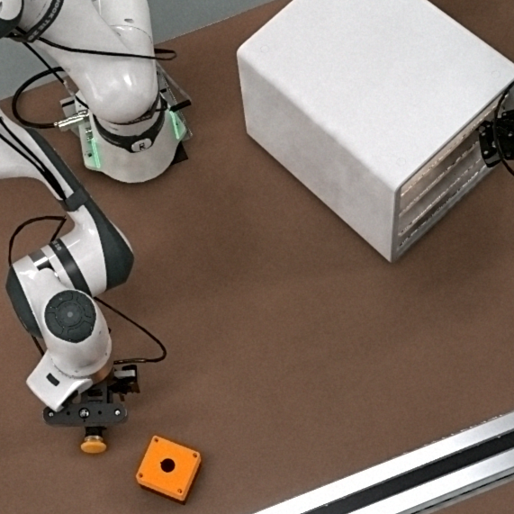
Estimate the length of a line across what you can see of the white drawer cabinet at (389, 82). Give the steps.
Actual span ≈ 37.6 cm
Opposite edges: (300, 181), (449, 17)
Span in the image = √((449 - 300)² + (181 - 17)²) = 222 px
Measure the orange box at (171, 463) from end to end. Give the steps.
Actual span ≈ 8.8 cm
Opposite edges: (159, 495), (179, 445)
Span in the image = √((179 - 159)² + (495 - 445)²) = 54 px
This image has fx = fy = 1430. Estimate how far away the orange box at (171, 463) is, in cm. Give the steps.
Distance from the camera = focal length · actual span / span in the image = 1430 · 8.8 / 54 = 233.0 cm
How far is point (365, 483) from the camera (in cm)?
103.5
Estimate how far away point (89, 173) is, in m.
2.515
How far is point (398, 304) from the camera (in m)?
2.345
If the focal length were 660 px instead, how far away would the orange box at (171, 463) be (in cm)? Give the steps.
Distance from the camera = focal length · actual span / span in the image = 660 · 8.8 / 54 = 107.6 cm
